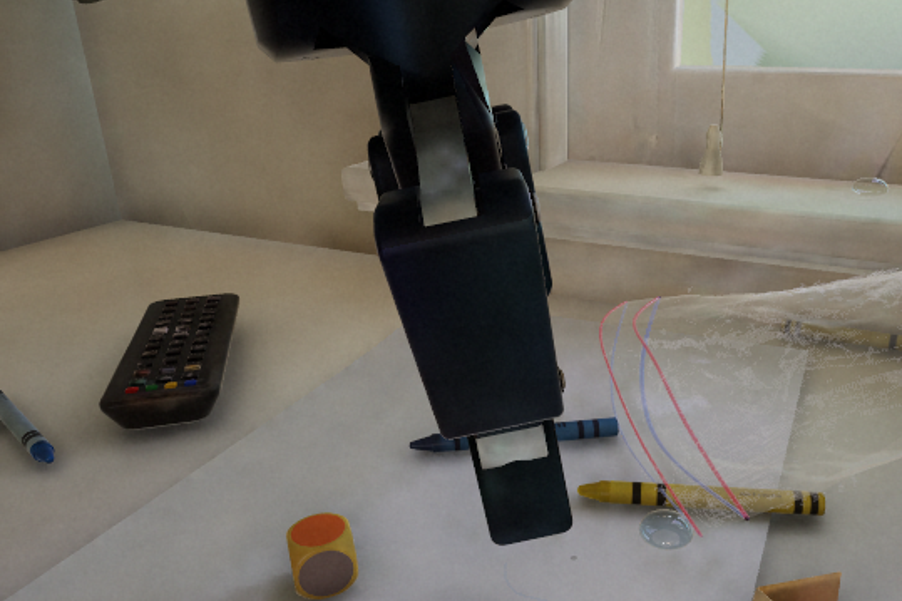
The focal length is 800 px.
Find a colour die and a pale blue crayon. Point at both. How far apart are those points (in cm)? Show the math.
Colour die: pixel (318, 543), depth ≈ 24.2 cm
Pale blue crayon: pixel (37, 449), depth ≈ 32.7 cm
Difference across the image ≈ 13.9 cm
Depth difference = 32.7 − 24.2 = 8.5 cm
Total distance = √(difference across the image² + depth difference²) = √(13.9² + 8.5²) = 16.3 cm
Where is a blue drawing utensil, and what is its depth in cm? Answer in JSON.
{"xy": [584, 431], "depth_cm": 32.9}
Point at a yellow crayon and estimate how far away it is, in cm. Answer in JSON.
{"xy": [643, 496], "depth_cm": 28.5}
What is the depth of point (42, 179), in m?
0.649
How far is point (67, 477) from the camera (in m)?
0.319
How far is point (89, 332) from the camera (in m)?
0.465
